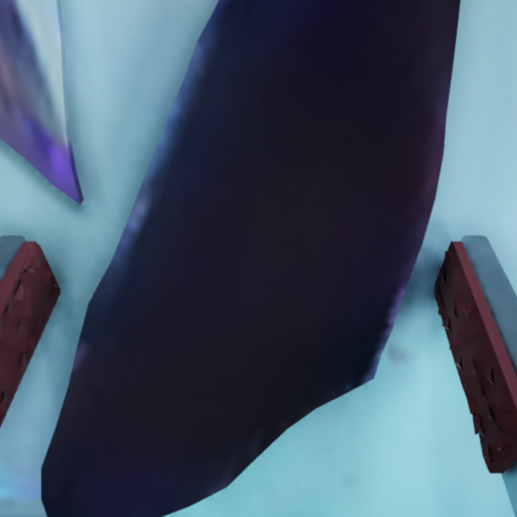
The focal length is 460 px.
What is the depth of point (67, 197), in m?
0.10
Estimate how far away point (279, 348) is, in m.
0.09
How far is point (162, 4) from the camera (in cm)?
9.1
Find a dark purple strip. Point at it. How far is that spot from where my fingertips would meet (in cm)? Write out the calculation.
Where the fingertips would meet: pixel (245, 266), depth ≈ 10.1 cm
Dark purple strip: pixel (303, 84), depth ≈ 7.7 cm
Ahead = object depth − fingertip depth = 7.7 − 10.1 = -2.4 cm
Right of the fingertips ≈ 1.2 cm
Down from the fingertips ≈ -3.2 cm
Distance = √(ahead² + right² + down²) = √((-2.4)² + 1.2² + (-3.2)²) = 4.2 cm
